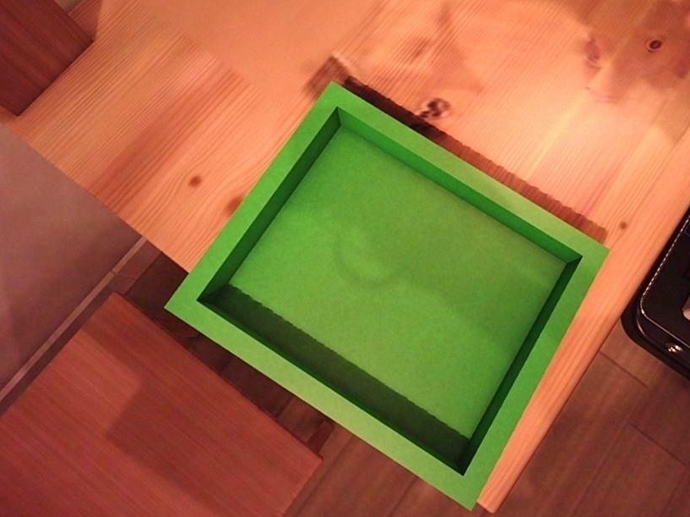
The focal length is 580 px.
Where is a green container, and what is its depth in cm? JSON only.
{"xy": [454, 290], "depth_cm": 65.1}
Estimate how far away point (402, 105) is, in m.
0.709
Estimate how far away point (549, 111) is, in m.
0.720
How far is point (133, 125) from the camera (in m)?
0.680
